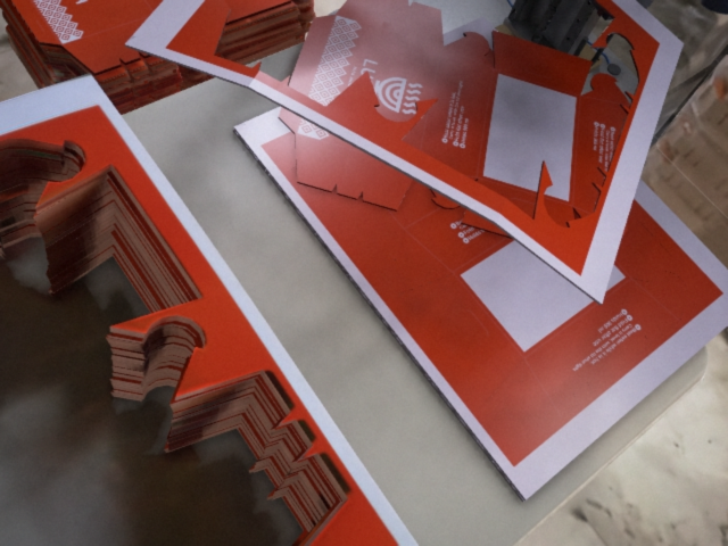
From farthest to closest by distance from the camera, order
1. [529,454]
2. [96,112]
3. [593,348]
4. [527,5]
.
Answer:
1. [527,5]
2. [593,348]
3. [529,454]
4. [96,112]

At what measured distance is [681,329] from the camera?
2.641ft

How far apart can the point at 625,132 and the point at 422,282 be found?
0.834 ft

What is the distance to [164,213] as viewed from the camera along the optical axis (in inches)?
22.83

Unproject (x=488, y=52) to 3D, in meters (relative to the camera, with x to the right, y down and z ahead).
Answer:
(0.157, -0.277, 0.944)

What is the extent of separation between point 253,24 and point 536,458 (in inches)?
28.92

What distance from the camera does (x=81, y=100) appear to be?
616 millimetres

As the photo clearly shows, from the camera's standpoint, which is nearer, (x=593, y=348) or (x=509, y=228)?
(x=509, y=228)

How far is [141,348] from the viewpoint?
557 mm

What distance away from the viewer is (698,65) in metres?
1.63

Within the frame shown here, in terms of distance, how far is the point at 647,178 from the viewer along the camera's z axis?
166.4 centimetres

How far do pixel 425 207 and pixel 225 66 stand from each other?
271 mm

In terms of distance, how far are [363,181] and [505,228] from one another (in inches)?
8.50

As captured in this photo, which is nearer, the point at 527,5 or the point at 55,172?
the point at 55,172

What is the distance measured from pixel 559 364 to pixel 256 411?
32.5 centimetres

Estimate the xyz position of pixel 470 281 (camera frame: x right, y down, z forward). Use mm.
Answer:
(111, 9, 779)

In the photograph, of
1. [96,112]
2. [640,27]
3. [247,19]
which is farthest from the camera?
[247,19]

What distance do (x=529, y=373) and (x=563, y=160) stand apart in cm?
27.8

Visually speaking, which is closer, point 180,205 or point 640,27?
point 180,205

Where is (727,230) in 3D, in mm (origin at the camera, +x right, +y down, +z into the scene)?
(756, -89, 1559)

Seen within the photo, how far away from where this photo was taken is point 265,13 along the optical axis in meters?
1.10

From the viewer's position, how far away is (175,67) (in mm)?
1042

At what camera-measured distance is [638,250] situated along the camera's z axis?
843 millimetres
